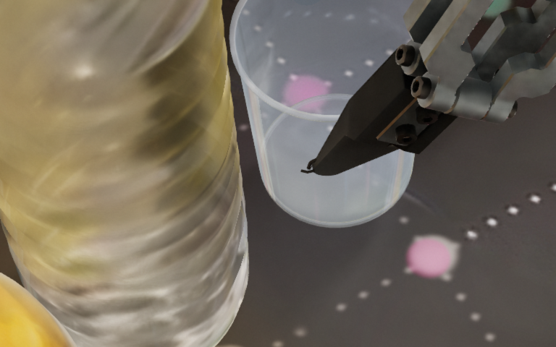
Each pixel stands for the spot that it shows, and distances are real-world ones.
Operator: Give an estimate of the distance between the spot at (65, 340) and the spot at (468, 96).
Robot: 4.6 inches
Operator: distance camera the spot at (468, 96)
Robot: 16.9 inches
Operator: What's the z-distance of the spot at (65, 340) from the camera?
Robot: 15.0 inches
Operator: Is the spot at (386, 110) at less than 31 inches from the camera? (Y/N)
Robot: Y
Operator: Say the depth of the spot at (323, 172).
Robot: 19.4 inches
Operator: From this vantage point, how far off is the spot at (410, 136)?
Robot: 17.9 inches
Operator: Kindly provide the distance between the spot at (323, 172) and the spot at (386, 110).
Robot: 1.9 inches
